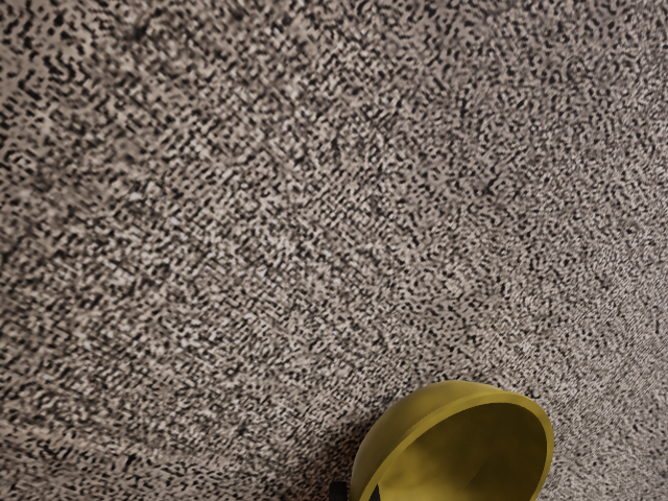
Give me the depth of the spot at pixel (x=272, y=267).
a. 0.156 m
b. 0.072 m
a
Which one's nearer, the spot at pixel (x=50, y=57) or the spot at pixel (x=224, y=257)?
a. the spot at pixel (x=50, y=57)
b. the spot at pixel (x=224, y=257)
a
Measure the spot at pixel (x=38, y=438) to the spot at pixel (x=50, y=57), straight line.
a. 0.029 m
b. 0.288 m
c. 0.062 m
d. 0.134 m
d
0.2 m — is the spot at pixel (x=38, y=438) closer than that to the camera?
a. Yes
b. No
a
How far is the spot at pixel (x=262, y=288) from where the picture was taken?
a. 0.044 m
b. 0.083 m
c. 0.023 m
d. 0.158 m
d
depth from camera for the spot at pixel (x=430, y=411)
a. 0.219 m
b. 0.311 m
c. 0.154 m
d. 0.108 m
c
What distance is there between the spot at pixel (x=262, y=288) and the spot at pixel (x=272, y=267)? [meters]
0.010 m
